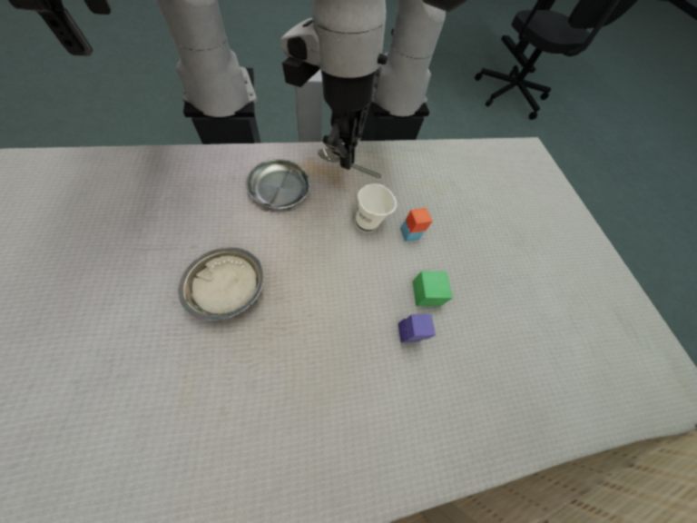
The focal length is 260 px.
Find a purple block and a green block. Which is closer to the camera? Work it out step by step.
Purple block: at (423, 323), depth ≈ 41.6 cm
Green block: at (424, 284), depth ≈ 47.0 cm
Depths: 41.6 < 47.0
Answer: purple block
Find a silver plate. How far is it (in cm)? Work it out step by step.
Position in the image: (268, 176)
Opposite edges: (246, 183), (310, 183)
Size in the image = 310 - 246 = 64 px
Actual size ≈ 14.0 cm
Depth = focal length × actual size / size in the image = 260 × 14.0 / 64 = 56.9 cm
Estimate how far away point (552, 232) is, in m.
0.63
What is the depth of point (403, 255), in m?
0.55
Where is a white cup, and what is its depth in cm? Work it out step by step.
Position in the image: (382, 200)
Opposite edges: (354, 222), (388, 188)
Size in the image = √((388 - 354)² + (222 - 188)²) = 48 px
Actual size ≈ 9.8 cm
Depth = focal length × actual size / size in the image = 260 × 9.8 / 48 = 53.1 cm
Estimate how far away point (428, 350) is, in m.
0.47
